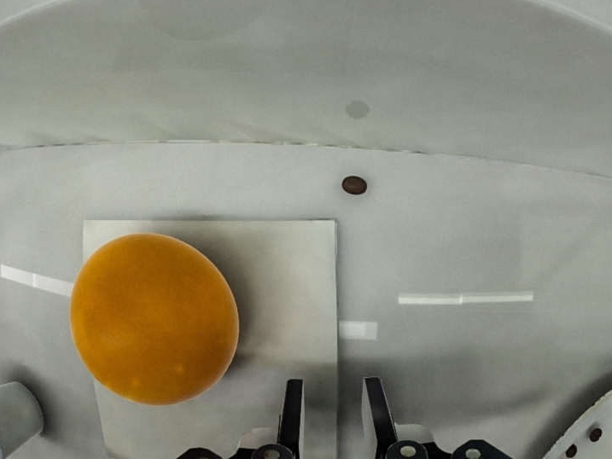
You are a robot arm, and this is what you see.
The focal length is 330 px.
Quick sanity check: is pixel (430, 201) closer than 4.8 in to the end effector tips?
Yep
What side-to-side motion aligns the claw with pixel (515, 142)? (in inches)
About 2.8 in right.
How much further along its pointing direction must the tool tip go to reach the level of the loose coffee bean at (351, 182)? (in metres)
Around 0.026 m forward.
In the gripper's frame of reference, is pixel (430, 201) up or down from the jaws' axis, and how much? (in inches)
The gripper's vertical error to pixel (430, 201), expressed in its own frame, is 3.0 in up.
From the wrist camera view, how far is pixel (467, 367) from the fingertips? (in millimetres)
63 mm, roughly.
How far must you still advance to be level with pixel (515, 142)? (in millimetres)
5 mm or so.
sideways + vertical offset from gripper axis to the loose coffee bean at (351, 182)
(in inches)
It's 0.3 in right and 3.3 in up in the gripper's frame.
